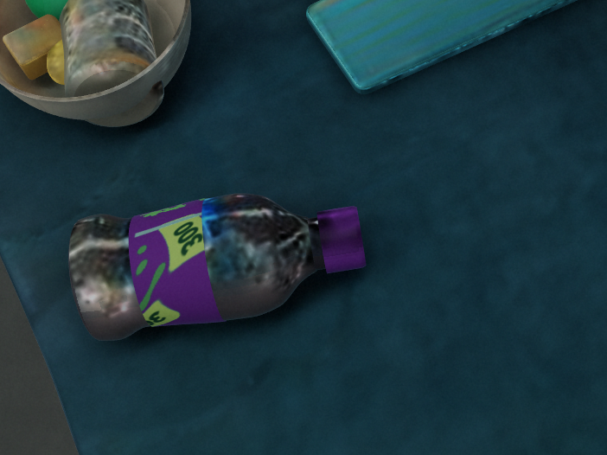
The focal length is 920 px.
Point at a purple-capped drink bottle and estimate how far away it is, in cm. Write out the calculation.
Position in the image: (145, 259)
Edge pixels: (70, 283), (320, 242)
Size in the image = sqrt((320 - 70)**2 + (283 - 242)**2) = 253 px
True size ~ 11.4 cm
Distance = focal length * true size / size in the image = 920 * 11.4 / 253 = 41.5 cm
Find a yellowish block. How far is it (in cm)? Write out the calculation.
Position in the image: (22, 41)
Edge pixels: (14, 59), (61, 36)
Size in the image = sqrt((61 - 14)**2 + (59 - 36)**2) = 52 px
True size ~ 2.7 cm
Distance = focal length * true size / size in the image = 920 * 2.7 / 52 = 47.8 cm
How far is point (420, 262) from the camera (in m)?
0.471
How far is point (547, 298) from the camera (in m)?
0.461
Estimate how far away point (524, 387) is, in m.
0.445
